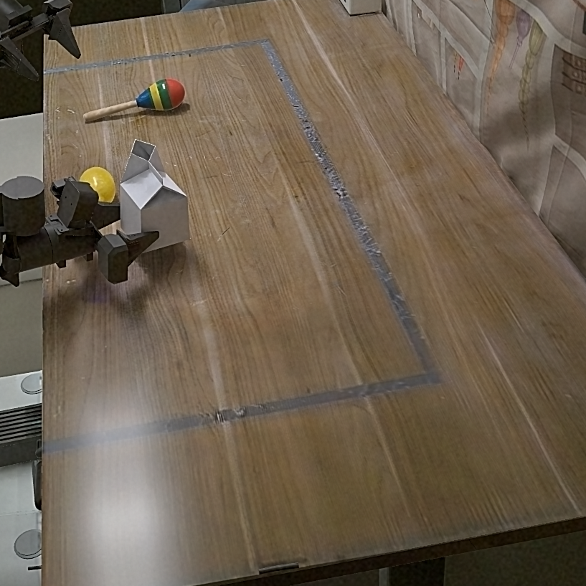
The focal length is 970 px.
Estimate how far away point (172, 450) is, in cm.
113.6
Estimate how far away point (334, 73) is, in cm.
188.8
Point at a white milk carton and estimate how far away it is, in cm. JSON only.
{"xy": [162, 211], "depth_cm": 137.9}
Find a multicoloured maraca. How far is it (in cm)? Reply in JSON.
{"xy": [161, 91], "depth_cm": 178.6}
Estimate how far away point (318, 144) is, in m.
1.67
